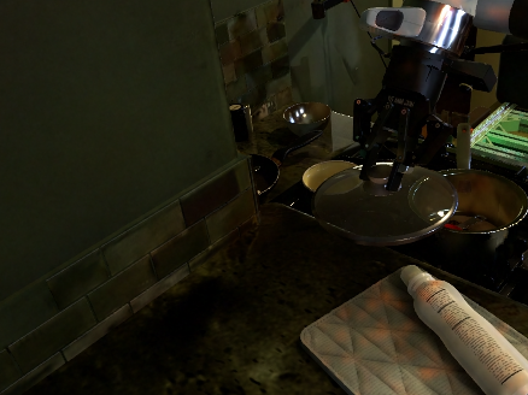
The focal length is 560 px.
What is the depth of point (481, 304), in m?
0.667
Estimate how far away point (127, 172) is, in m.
0.655
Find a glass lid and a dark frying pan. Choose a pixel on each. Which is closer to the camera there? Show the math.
Glass lid: at (427, 200), depth ~ 70.8 cm
Dark frying pan: at (268, 167), depth ~ 128.3 cm
Depths: 70.8 < 128.3
Answer: glass lid
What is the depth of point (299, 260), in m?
0.771
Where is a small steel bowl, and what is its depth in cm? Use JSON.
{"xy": [310, 113], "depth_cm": 146.4}
